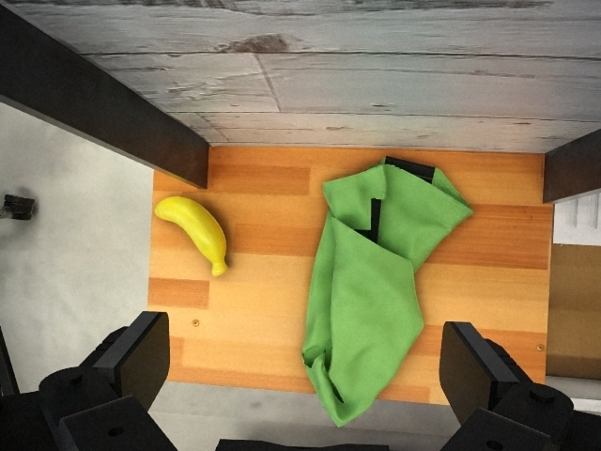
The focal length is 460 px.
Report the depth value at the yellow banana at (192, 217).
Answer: 17 inches
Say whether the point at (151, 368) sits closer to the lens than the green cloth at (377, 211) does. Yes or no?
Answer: yes
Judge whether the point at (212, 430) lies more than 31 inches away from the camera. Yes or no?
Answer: yes
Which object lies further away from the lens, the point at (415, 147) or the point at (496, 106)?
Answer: the point at (415, 147)
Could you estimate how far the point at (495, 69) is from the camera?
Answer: 10 inches
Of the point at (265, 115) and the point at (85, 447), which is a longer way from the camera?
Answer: the point at (265, 115)
